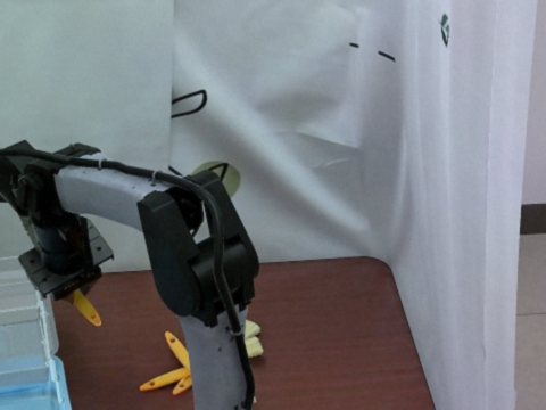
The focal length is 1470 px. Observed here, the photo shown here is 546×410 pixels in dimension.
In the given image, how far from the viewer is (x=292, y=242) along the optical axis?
214.5 centimetres

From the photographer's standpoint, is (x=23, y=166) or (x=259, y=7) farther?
(x=259, y=7)

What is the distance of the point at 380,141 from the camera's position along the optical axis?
1.979 m

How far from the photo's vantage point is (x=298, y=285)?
6.939 feet

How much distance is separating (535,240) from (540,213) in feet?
0.218

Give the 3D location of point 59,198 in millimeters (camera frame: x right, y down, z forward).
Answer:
(-237, -7, 1632)

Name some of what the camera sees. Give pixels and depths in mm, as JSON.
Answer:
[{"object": "yellow paintbrush", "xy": [83, 308], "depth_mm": 1852}]

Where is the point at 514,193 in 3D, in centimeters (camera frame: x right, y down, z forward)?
(21.3, -1.1, 129.5)

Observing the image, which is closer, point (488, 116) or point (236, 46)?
point (488, 116)

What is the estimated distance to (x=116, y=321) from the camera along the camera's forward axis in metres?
2.041

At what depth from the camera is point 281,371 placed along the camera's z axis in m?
1.964

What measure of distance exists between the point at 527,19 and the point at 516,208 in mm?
185

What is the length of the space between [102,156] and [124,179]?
85 millimetres

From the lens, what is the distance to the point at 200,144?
202.7 centimetres

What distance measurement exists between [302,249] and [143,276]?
0.768 ft

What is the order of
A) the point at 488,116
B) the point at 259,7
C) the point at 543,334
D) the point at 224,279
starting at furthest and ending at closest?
the point at 543,334
the point at 259,7
the point at 224,279
the point at 488,116

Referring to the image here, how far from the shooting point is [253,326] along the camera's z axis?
202.2 cm

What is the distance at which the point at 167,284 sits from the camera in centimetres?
149.6
